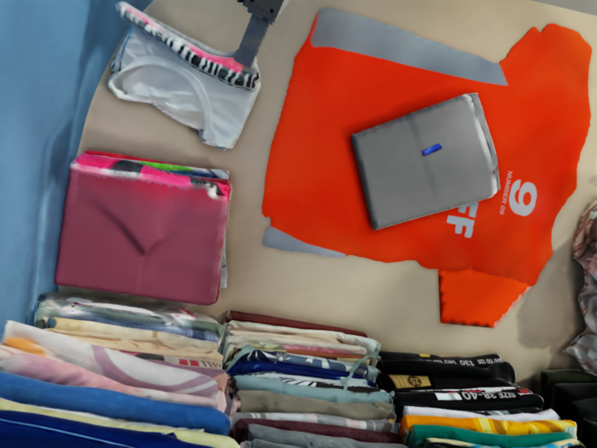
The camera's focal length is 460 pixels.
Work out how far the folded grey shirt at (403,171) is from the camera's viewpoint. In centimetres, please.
Approximately 83.4 cm
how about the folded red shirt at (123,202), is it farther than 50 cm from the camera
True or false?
True
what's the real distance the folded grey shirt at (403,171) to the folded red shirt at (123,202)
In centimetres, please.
Approximately 48.5 cm
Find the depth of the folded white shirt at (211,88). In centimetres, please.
Approximately 76.8 cm
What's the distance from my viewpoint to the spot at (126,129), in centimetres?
Approximately 79.2 cm
